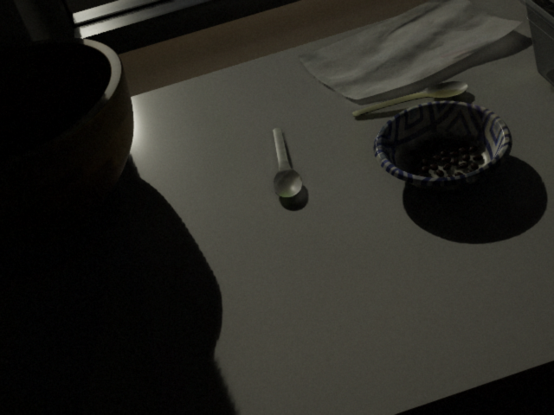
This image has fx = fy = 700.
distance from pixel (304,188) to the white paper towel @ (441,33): 367 millimeters.
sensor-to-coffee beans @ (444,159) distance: 803 millimeters.
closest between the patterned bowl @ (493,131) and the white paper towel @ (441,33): The patterned bowl.
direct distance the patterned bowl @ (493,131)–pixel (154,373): 453 millimeters.
